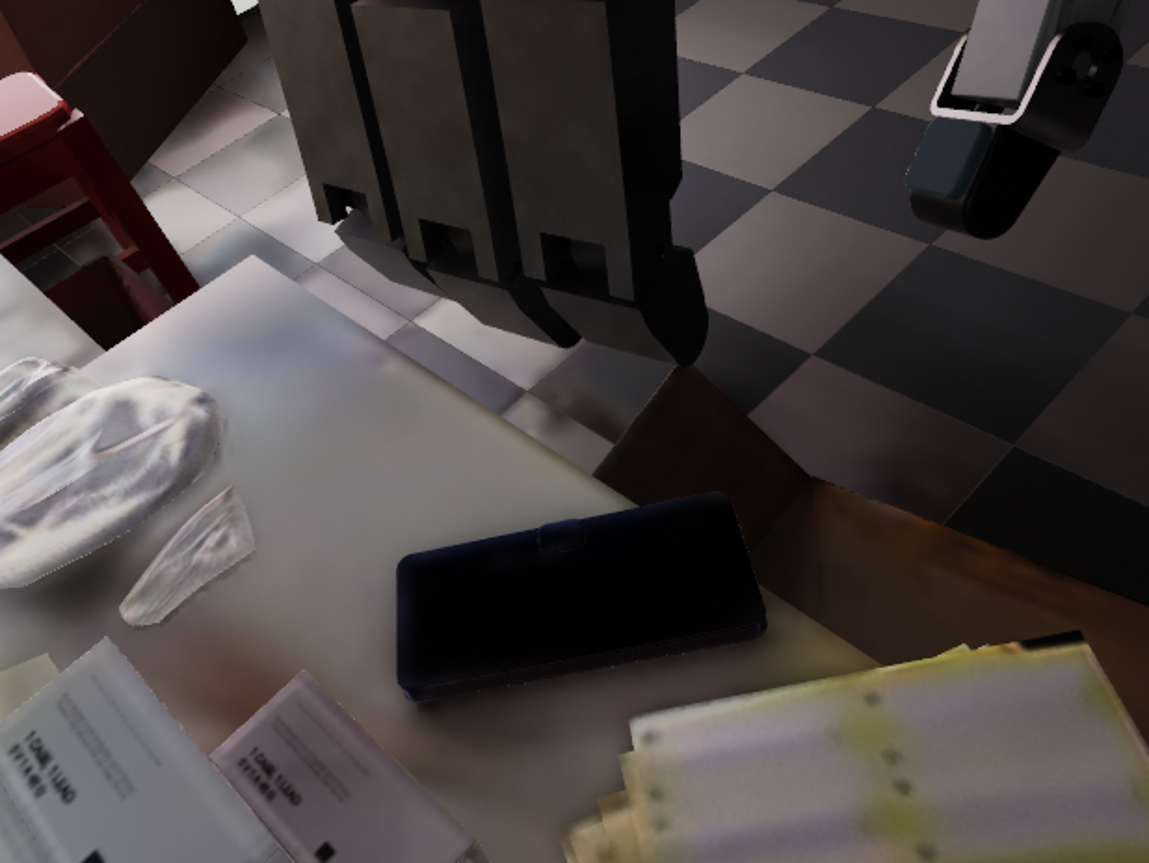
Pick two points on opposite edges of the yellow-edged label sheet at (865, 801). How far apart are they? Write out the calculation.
True size ≈ 18.9 cm
Opposite edges: (652, 843), (1148, 747)
Size in pixels = √((1148 − 652)² + (843 − 747)²) = 505 px
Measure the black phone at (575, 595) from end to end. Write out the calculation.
True size ≈ 17.0 cm
Opposite edges: (396, 629), (750, 562)
Size in pixels = √((750 − 396)² + (629 − 562)²) = 360 px
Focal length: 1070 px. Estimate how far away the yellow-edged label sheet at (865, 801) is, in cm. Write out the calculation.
Distance from the camera = focal length × true size / size in pixels = 1070 × 18.9 / 505 = 40.0 cm
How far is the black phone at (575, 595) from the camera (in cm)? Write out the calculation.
Distance from the camera = focal length × true size / size in pixels = 1070 × 17.0 / 360 = 50.5 cm
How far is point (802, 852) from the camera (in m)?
0.401
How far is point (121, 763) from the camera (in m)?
0.303
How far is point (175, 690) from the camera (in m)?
0.535
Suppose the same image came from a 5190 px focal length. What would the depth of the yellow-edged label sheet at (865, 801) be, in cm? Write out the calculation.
Distance from the camera = focal length × true size / size in pixels = 5190 × 18.9 / 505 = 194.2 cm
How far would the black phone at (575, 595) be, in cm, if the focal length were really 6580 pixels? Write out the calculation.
Distance from the camera = focal length × true size / size in pixels = 6580 × 17.0 / 360 = 310.7 cm
